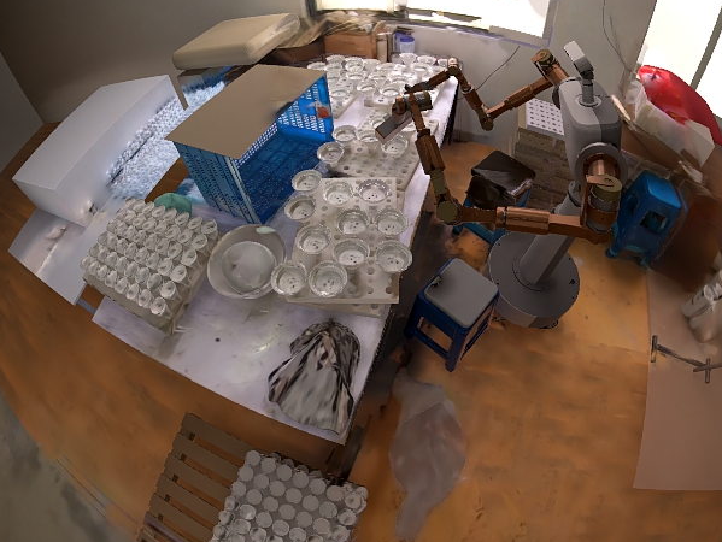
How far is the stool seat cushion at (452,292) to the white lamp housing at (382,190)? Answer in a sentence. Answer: They're about 53.8 cm apart.
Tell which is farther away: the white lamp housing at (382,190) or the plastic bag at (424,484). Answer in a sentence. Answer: That's the plastic bag.
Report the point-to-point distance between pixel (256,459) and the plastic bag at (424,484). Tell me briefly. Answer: Around 84.5 cm, point to point.
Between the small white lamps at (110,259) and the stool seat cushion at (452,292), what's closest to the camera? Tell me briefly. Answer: Going with the small white lamps.
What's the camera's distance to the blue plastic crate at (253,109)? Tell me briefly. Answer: Approximately 110.8 cm.
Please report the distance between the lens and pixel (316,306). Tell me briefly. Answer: 112.2 cm.
